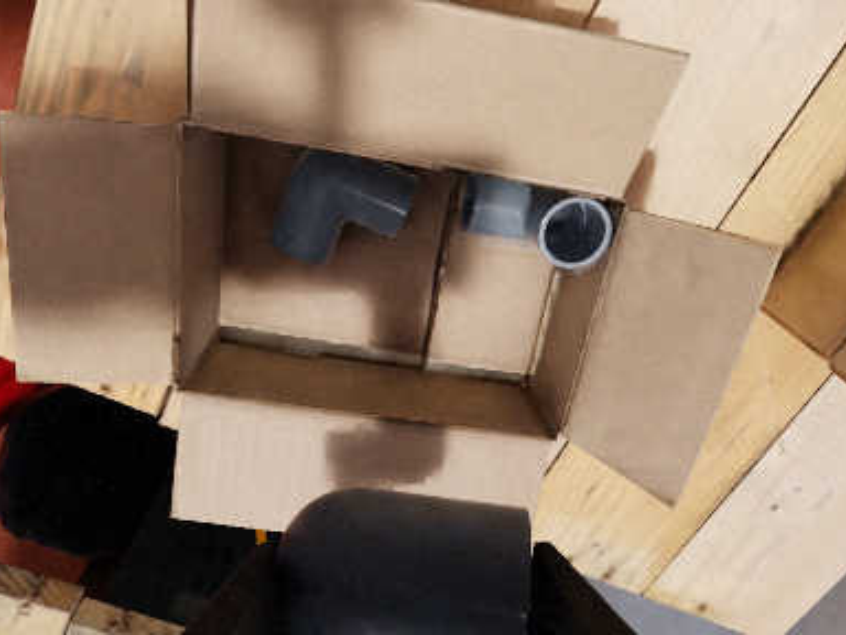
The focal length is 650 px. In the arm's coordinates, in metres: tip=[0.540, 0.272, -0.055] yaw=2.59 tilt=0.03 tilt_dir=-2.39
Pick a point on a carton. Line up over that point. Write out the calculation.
Carton: at (842, 281)
Spot straight below the gripper: (404, 551)
Gap right in the image ≈ 0.175 m
Gap up in the image ≈ 0.004 m
Image right, in the arm's axes = (cos(yaw), sin(yaw)) = (cos(2.59), sin(2.59)) = (-0.852, 0.524)
Image up, in the arm's axes = (-sin(yaw), cos(yaw)) = (-0.524, -0.852)
Move = gap right × image right + gap up × image up = 0.175 × (-0.852, 0.524) + 0.004 × (-0.524, -0.852) = (-0.151, 0.088) m
Target = tip + move = (0.540, 0.272) + (-0.151, 0.088) = (0.389, 0.360) m
Distance to move = √((-0.151)² + 0.088²) = 0.175 m
Lined up to begin with (within 0.02 m)? 0.175 ≥ 0.02, so no
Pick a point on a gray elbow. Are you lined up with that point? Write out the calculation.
Gray elbow: at (311, 201)
Spot straight below the gripper: (404, 551)
Gap right in the image ≈ -0.033 m
Gap up in the image ≈ 0.034 m
Image right, in the arm's axes = (cos(yaw), sin(yaw)) = (cos(2.59), sin(2.59)) = (-0.852, 0.524)
Image up, in the arm's axes = (-sin(yaw), cos(yaw)) = (-0.524, -0.852)
Move = gap right × image right + gap up × image up = -0.033 × (-0.852, 0.524) + 0.034 × (-0.524, -0.852) = (0.010, -0.046) m
Target = tip + move = (0.540, 0.272) + (0.010, -0.046) = (0.550, 0.226) m
Distance to move = √(0.010² + (-0.046)²) = 0.047 m
Lined up (within 0.02 m)? 0.047 ≥ 0.02, so no
